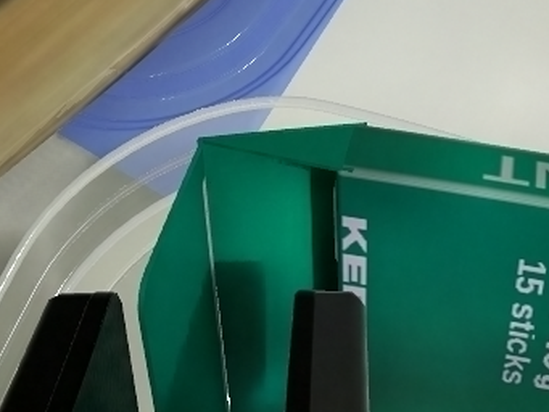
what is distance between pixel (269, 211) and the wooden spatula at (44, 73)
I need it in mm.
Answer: 78
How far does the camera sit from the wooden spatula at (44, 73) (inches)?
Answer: 7.0
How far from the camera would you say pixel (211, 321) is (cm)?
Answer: 12.1
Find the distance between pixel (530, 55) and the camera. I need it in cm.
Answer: 18.7
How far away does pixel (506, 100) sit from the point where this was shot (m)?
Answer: 0.186
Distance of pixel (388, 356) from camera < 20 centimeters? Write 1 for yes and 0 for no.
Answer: 1
